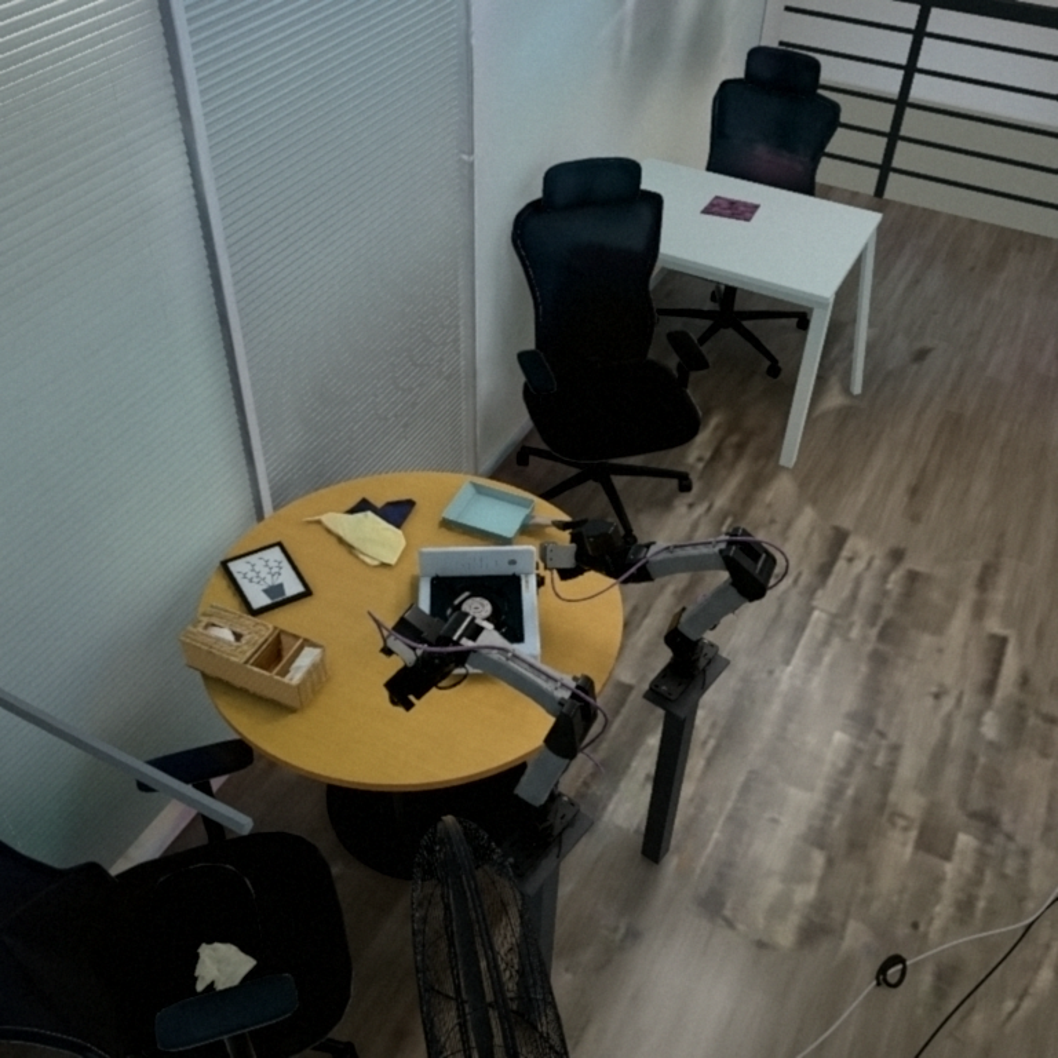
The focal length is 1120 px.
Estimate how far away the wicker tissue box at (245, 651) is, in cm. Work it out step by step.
Physical size ≈ 33.0 cm
Edge pixels: (184, 628), (323, 682)
Size in pixels = √((323 - 184)² + (682 - 628)²) = 149 px
Distance from the camera = focal length · physical size / size in pixels = 1120 · 33.0 / 149 = 248.1 cm
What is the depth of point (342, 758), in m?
2.35
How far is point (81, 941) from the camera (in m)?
2.29
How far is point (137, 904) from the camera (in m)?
2.42
